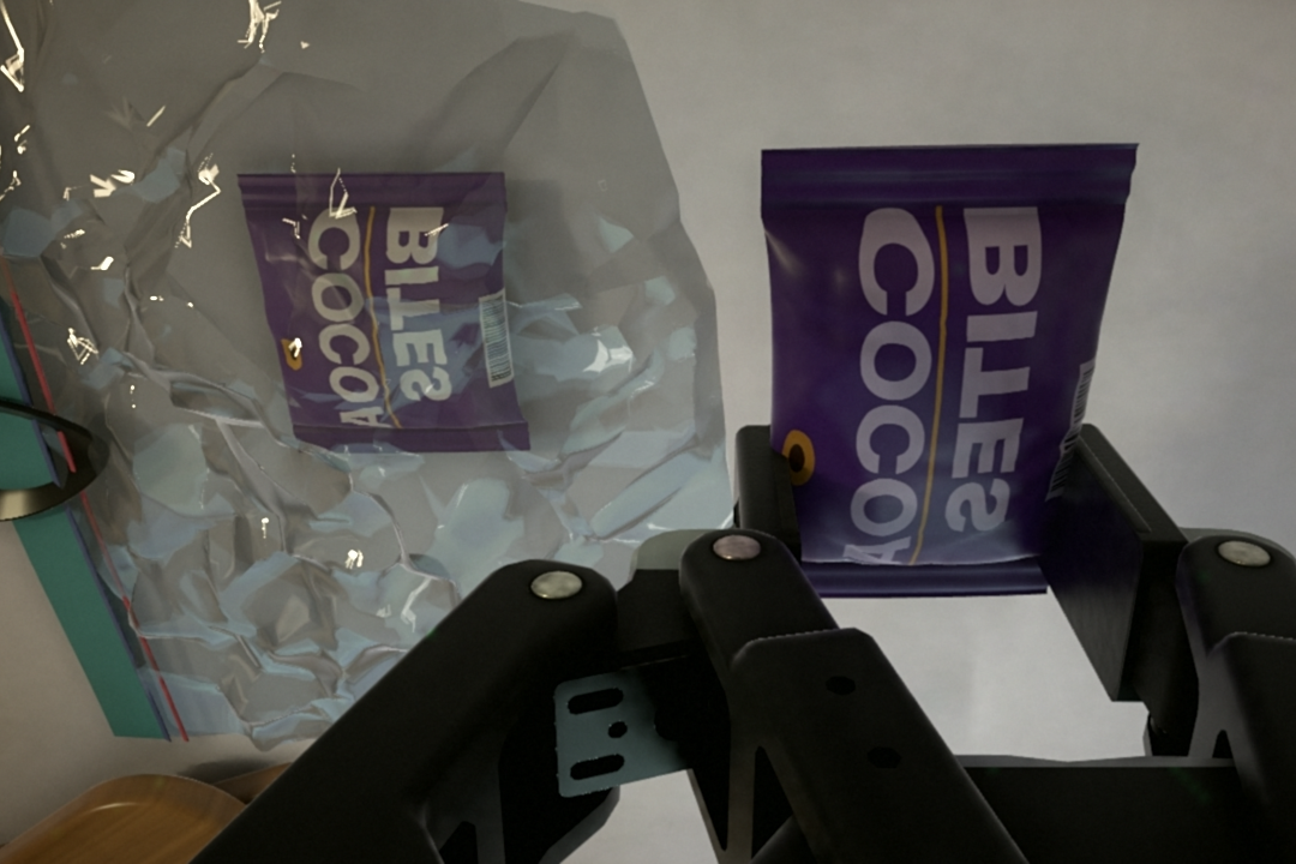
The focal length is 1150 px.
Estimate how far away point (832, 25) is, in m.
0.20
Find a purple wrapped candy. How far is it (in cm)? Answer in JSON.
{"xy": [879, 406], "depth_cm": 14.1}
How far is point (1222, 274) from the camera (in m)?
0.22
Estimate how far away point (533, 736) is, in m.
0.11
